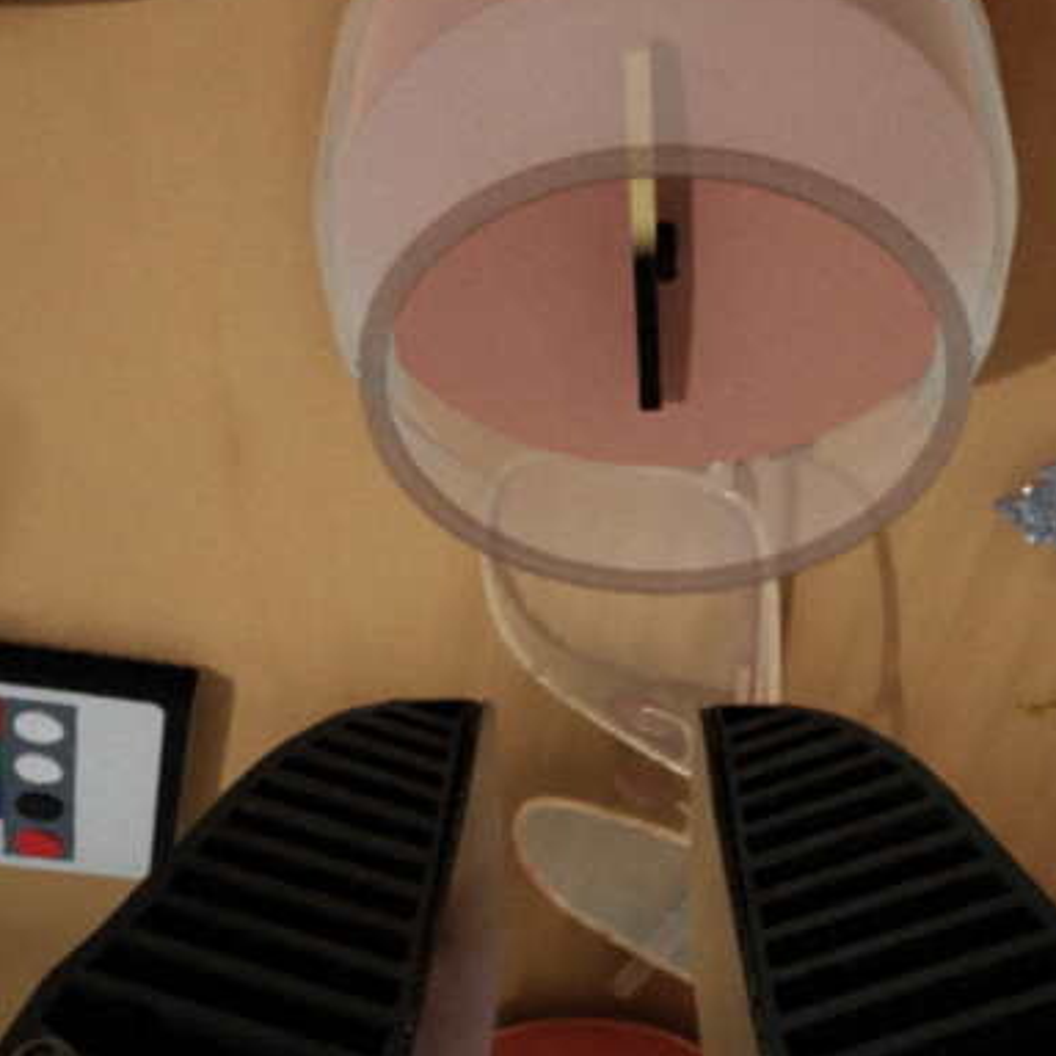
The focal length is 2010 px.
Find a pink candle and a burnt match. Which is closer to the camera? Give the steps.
Pink candle: pixel (778, 59), depth ≈ 16.5 cm
Burnt match: pixel (649, 310), depth ≈ 19.6 cm
Comparison: 16.5 < 19.6
Closer to the camera: pink candle
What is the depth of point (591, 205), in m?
0.193
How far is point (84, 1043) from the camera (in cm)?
11.8
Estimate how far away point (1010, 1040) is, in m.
0.115
